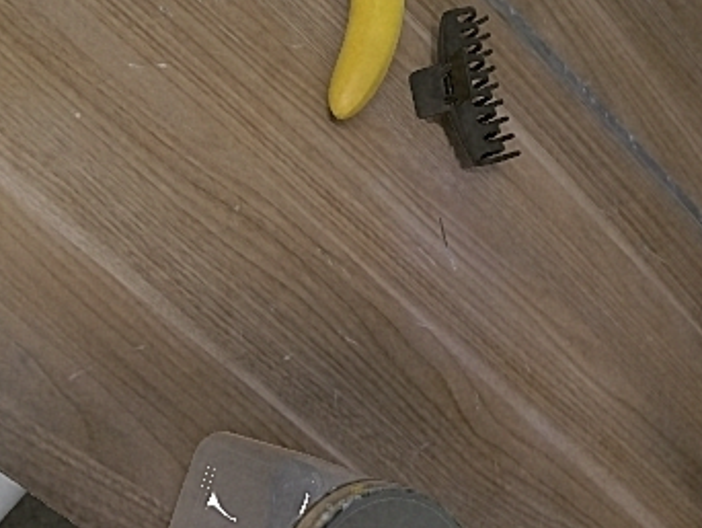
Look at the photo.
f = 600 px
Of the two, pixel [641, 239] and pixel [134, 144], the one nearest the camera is pixel [134, 144].
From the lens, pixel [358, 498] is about 0.220 meters away.
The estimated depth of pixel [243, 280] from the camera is 0.346 meters.
